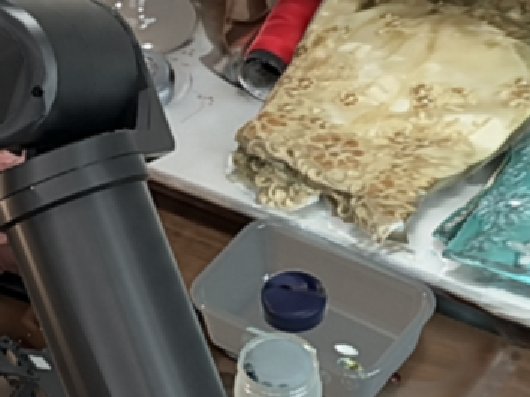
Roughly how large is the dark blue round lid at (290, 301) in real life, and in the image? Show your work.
Real size ≈ 5.3 cm
Endpoints: (260, 301), (327, 301)
Size in the image = 327 - 260 = 67 px
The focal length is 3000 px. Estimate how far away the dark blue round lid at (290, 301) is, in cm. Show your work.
Depth = focal length × real size / size in the image = 3000 × 5.3 / 67 = 237.3 cm
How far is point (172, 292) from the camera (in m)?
1.688
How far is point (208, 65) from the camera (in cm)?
251.0
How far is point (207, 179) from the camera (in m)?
2.409
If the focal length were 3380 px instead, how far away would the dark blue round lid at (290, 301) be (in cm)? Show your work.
Depth = focal length × real size / size in the image = 3380 × 5.3 / 67 = 267.4 cm
